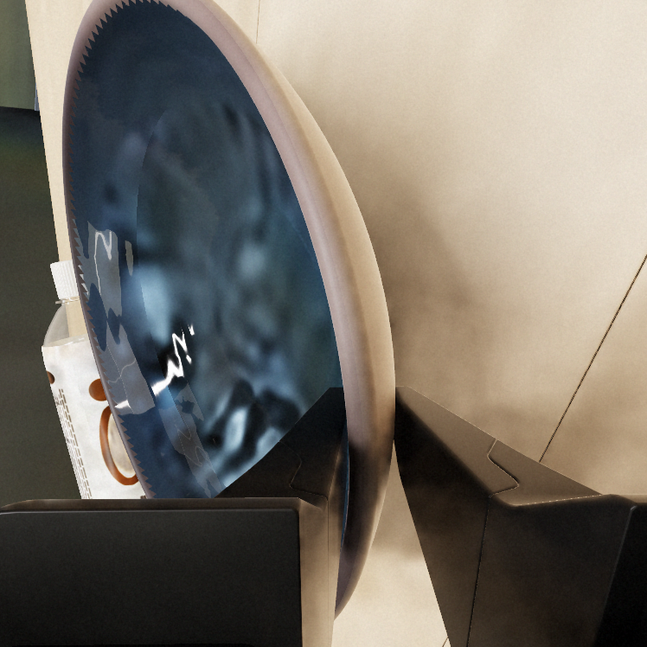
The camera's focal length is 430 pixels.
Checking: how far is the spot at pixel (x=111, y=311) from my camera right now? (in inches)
8.9 in

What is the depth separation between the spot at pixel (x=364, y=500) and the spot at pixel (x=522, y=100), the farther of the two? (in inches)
1.1 in

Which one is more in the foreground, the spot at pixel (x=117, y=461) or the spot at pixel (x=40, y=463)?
the spot at pixel (x=117, y=461)

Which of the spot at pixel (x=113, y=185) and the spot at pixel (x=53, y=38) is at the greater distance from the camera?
the spot at pixel (x=53, y=38)

